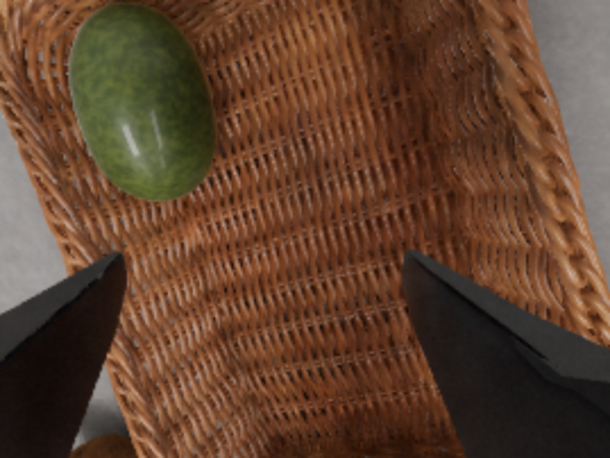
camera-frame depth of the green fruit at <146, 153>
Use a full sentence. Along the camera's viewing axis, the green fruit at <146, 153> is 18.3 cm out.
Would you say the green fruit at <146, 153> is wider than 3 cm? Yes.
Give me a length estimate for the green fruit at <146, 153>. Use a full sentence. The maximum extent of the green fruit at <146, 153> is roughly 8.2 cm.
